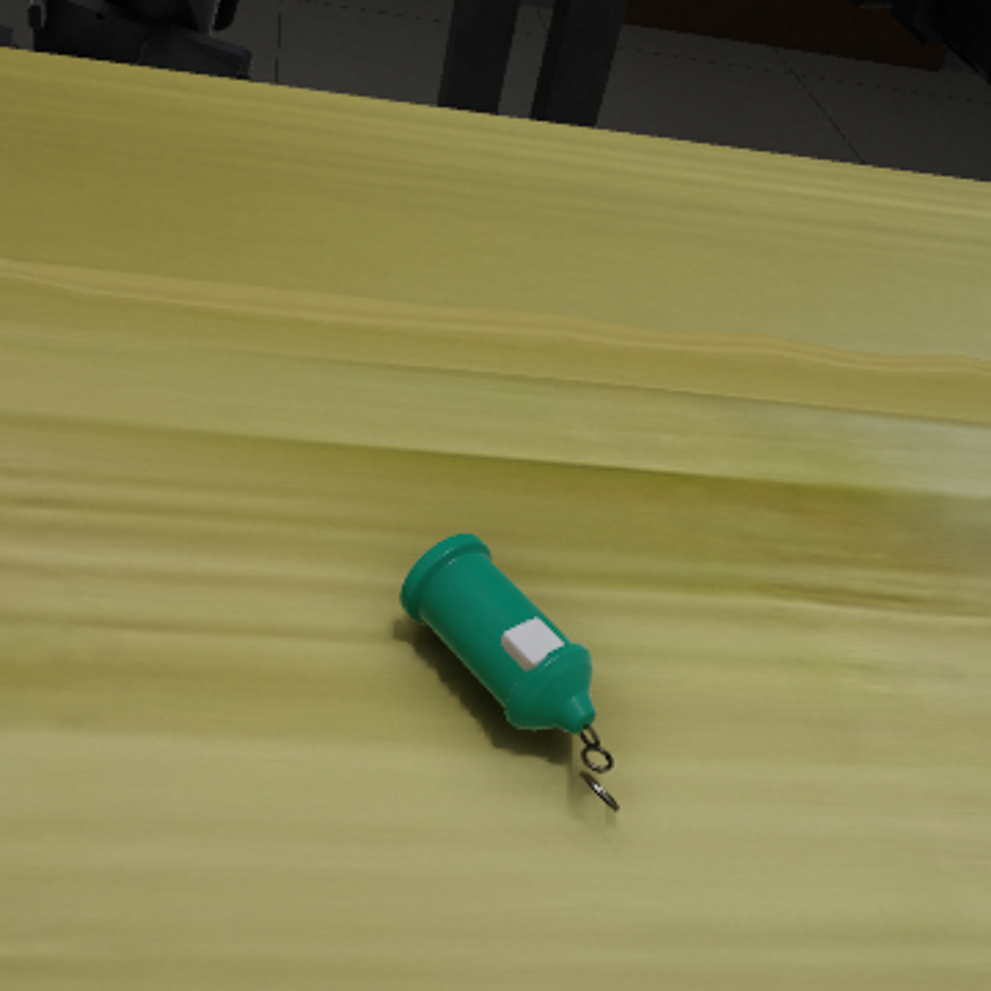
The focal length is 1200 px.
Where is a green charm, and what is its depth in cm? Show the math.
Position in the image: (524, 684)
Opposite edges: (422, 556), (599, 738)
Apparent size = √((599 - 422)² + (738 - 556)²) = 254 px
Actual size ≈ 4.3 cm
Depth = focal length · actual size / apparent size = 1200 · 4.3 / 254 = 20.3 cm
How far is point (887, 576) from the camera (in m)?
0.258
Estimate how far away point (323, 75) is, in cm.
231.8
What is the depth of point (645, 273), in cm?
34.4
